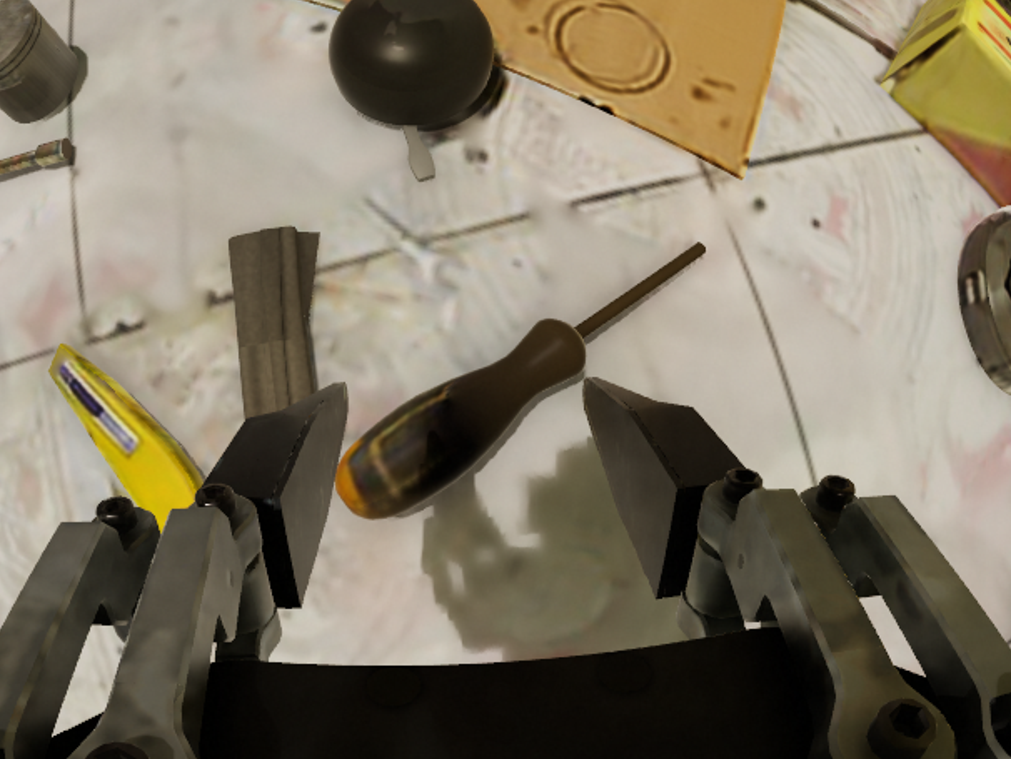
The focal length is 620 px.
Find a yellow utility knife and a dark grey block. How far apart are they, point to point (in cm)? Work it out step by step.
Yellow utility knife: at (109, 414), depth ≈ 24.2 cm
Dark grey block: at (271, 379), depth ≈ 24.5 cm
Offset across the image ≈ 7.7 cm
Depth offset = 24.5 - 24.2 = 0.3 cm
Straight-line distance = √(offset across the image² + depth offset²) = √(7.7² + 0.3²) = 7.7 cm
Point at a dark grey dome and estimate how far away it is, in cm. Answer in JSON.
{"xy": [386, 60], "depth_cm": 24.6}
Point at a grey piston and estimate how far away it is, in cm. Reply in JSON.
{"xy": [9, 54], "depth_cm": 23.8}
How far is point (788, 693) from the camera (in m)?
0.04
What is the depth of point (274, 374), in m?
0.24
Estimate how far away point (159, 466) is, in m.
0.24
